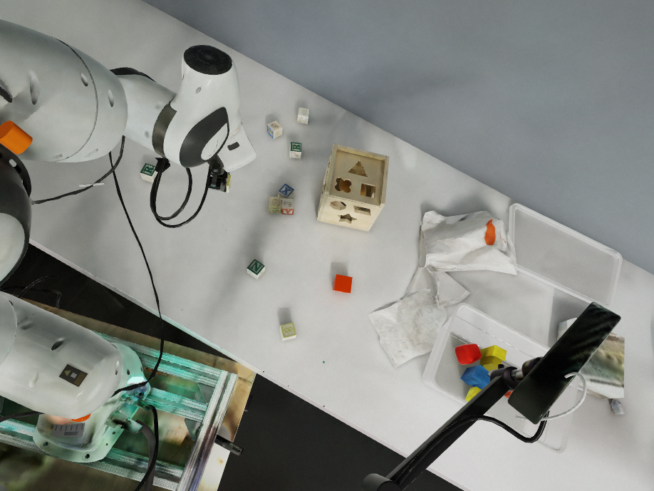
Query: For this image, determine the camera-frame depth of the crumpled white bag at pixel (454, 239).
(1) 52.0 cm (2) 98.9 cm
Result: 2
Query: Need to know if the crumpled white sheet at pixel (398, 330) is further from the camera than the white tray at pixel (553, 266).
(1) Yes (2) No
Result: 2
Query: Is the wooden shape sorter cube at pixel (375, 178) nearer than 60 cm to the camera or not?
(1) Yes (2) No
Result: 2
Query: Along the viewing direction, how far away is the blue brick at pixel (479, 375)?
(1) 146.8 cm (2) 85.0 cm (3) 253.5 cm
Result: 2
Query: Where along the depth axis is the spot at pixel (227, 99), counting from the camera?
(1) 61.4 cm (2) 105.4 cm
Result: 1
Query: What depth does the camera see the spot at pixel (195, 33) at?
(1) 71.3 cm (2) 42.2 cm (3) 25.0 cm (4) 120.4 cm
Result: 4
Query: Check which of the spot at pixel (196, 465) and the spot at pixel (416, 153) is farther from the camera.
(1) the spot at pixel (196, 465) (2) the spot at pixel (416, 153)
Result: 2
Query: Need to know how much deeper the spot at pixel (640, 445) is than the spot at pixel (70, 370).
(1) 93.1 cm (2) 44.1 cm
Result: 2
